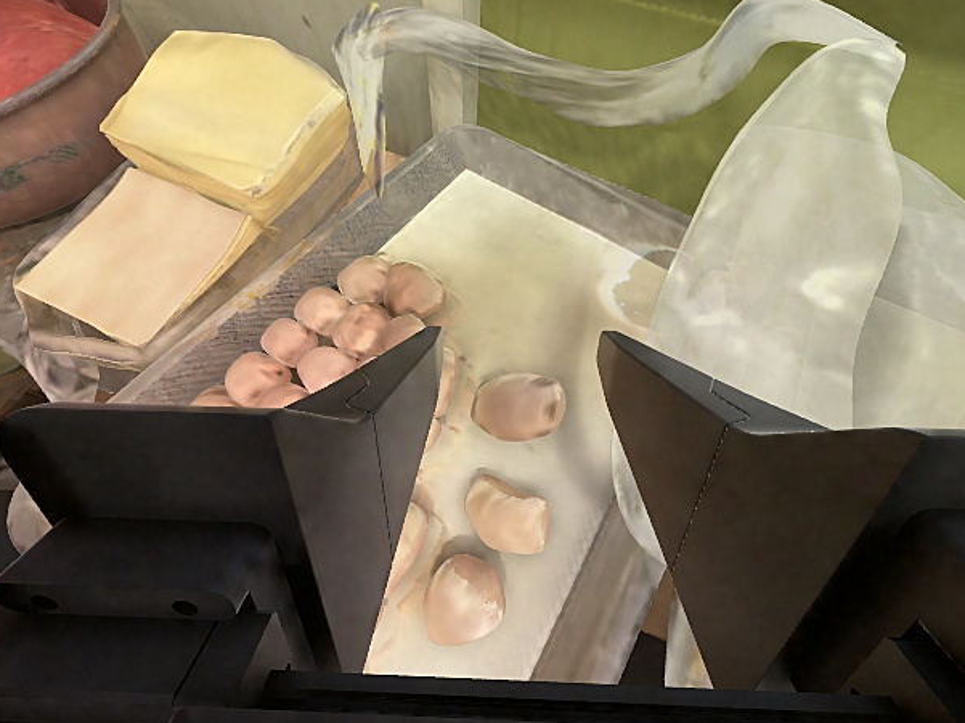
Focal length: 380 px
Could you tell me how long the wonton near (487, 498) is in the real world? about 44 mm
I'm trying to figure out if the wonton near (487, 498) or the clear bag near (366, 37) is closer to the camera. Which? the wonton
